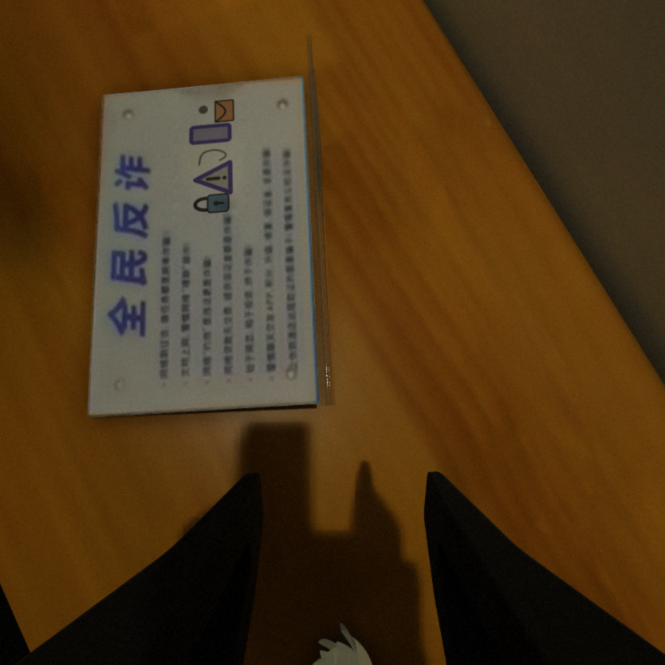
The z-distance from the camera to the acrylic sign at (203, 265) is 196 mm.
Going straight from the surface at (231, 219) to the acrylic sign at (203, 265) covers 24 mm.
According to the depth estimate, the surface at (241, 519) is 87 mm from the camera.
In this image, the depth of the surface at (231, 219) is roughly 198 mm.
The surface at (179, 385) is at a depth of 188 mm.
